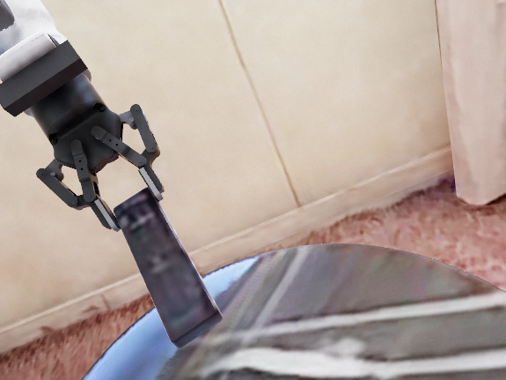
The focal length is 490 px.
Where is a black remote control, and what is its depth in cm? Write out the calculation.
Location: (165, 272)
Endpoints: (142, 279), (188, 253)
Size in the image = √((188 − 142)² + (279 − 253)²) = 53 px
Actual size ≈ 4.9 cm
Depth = focal length × actual size ÷ size in the image = 490 × 4.9 ÷ 53 = 45.3 cm
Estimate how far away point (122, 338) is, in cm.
55.4
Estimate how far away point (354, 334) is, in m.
0.451
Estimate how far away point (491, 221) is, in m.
1.112
